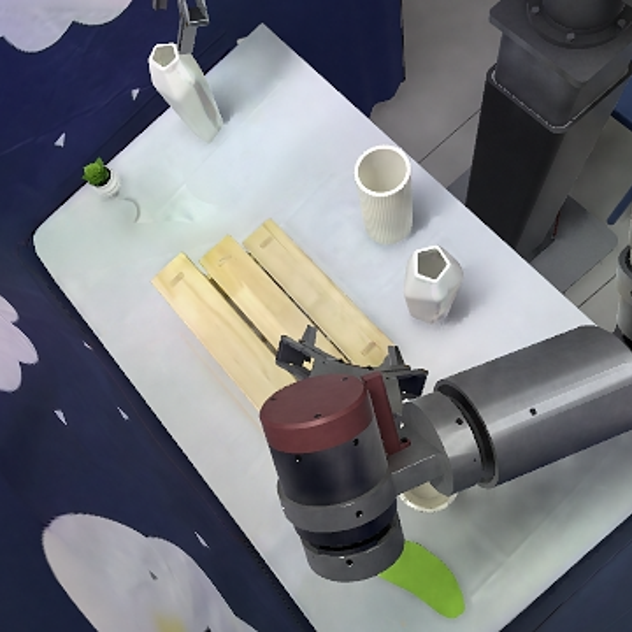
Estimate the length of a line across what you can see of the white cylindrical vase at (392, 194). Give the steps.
True span ≈ 7.9 cm
Edges: (358, 194), (412, 194)
Apparent span = 412 - 358 = 54 px
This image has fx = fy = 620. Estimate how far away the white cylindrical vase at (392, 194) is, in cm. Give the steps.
Depth = focal length * true span / apparent span = 620 * 7.9 / 54 = 90.7 cm
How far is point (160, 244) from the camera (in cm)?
112.8
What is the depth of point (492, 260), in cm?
97.3
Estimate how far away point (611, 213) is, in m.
1.601
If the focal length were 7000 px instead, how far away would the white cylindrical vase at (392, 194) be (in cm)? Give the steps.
Depth = focal length * true span / apparent span = 7000 * 7.9 / 54 = 1024.1 cm
